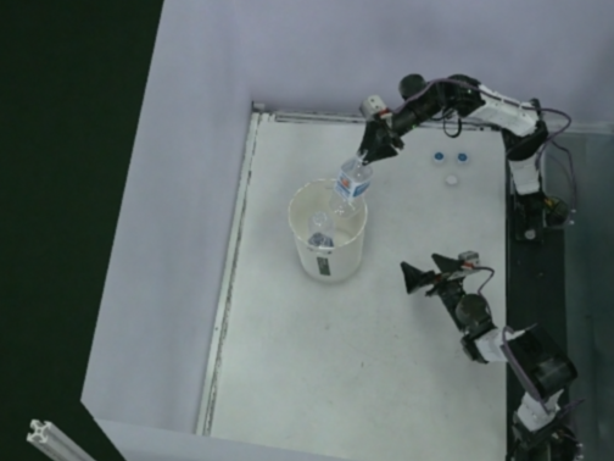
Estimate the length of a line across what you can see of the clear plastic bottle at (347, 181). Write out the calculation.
True size ~ 7.4 cm
Endpoints: (337, 177), (367, 189)
Size in the image = sqrt((367 - 337)**2 + (189 - 177)**2) = 32 px
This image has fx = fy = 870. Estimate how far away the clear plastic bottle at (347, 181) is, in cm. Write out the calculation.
Depth = focal length * true size / size in the image = 870 * 7.4 / 32 = 201.2 cm
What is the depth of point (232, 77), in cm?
227.9
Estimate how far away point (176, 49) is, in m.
1.644
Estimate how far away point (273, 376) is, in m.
2.199
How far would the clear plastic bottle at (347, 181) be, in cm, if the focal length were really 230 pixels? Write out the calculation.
Depth = focal length * true size / size in the image = 230 * 7.4 / 32 = 53.2 cm
